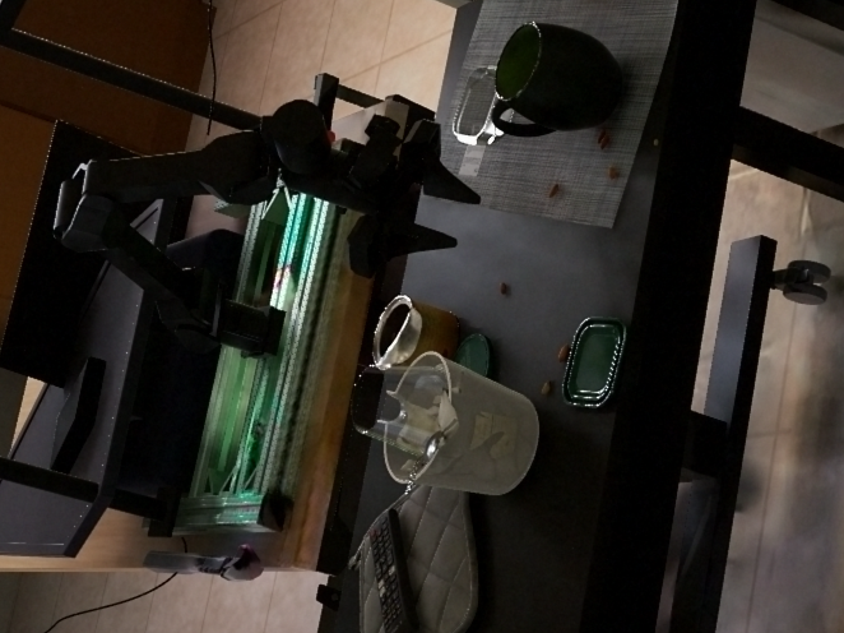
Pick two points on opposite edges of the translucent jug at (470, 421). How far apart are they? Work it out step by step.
Actual size: about 11.7 cm
Opposite edges: (461, 489), (478, 374)
Size in the image = sqrt((478 - 461)^2 + (489 - 374)^2) = 116 px
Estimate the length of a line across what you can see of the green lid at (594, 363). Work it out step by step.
Actual size: about 9.0 cm
Opposite edges: (583, 406), (606, 318)
Size in the image = sqrt((606 - 583)^2 + (406 - 318)^2) = 91 px
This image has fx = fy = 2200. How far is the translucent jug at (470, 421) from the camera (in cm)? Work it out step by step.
Depth = focal length * actual size / size in the image = 2200 * 11.7 / 116 = 221.9 cm
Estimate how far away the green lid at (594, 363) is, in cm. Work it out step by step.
Depth = focal length * actual size / size in the image = 2200 * 9.0 / 91 = 217.6 cm
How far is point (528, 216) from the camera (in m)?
2.38
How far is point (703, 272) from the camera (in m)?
2.20
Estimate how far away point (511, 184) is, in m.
2.43
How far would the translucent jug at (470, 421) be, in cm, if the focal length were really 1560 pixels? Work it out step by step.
Depth = focal length * actual size / size in the image = 1560 * 11.7 / 116 = 157.3 cm
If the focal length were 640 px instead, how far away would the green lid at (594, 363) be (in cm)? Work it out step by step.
Depth = focal length * actual size / size in the image = 640 * 9.0 / 91 = 63.3 cm
